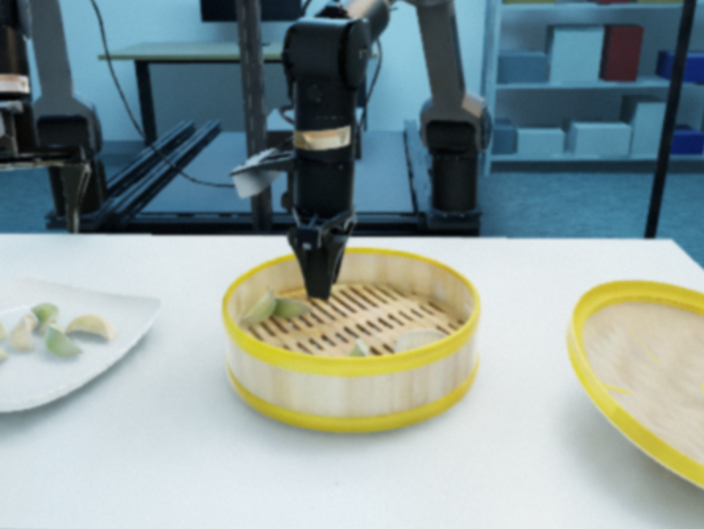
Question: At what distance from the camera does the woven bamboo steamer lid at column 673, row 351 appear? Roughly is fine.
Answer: 65 centimeters

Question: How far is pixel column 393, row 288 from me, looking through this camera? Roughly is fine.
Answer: 80 centimeters

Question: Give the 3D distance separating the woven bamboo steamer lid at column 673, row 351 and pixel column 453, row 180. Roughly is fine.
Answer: 45 centimeters

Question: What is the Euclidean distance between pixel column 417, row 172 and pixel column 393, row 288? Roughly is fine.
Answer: 57 centimeters

